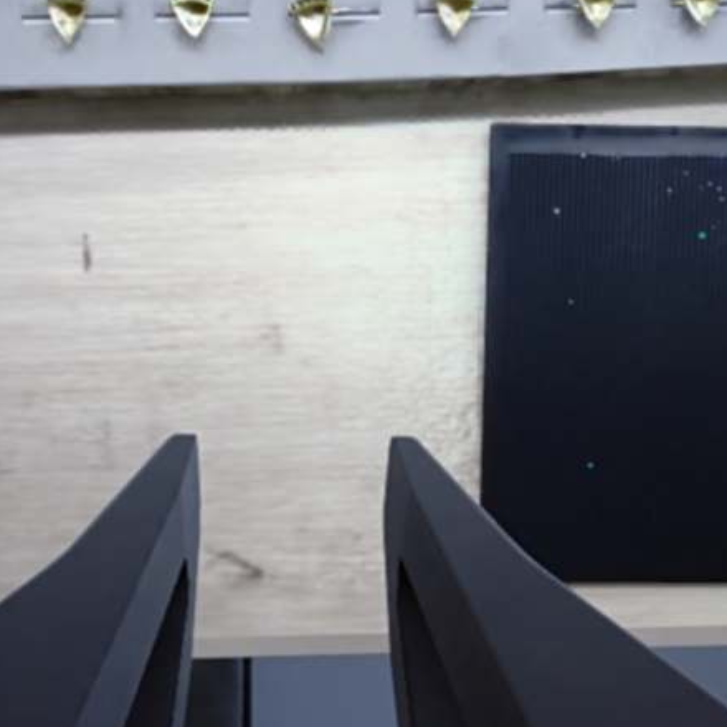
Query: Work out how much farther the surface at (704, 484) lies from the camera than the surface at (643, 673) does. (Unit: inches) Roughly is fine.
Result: approximately 7 in
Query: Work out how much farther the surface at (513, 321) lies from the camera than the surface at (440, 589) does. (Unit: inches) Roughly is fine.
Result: approximately 6 in
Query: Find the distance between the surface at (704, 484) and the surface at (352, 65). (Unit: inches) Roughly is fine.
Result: approximately 5 in
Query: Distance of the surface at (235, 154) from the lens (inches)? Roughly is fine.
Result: approximately 8 in
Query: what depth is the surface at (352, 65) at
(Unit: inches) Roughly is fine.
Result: approximately 8 in
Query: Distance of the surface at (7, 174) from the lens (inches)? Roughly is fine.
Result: approximately 8 in
